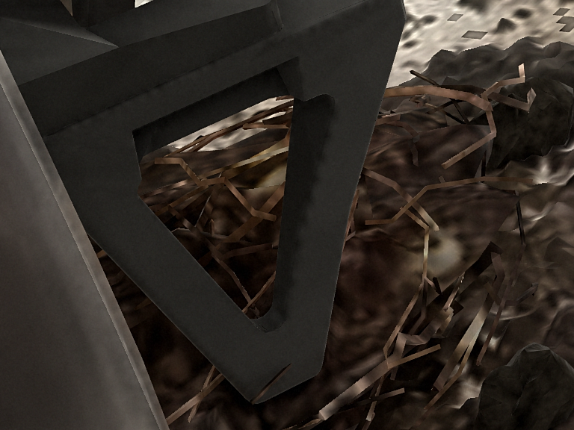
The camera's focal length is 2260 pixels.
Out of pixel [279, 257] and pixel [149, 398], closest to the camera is pixel [149, 398].
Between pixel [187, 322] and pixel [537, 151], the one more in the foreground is pixel [187, 322].
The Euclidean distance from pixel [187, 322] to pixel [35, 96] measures 6 cm.
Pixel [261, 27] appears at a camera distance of 35 cm.
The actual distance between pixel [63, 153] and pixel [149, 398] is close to 5 cm.
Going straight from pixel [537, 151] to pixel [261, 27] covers 16 cm.
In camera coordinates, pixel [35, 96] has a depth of 34 cm.
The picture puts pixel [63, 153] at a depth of 34 cm.
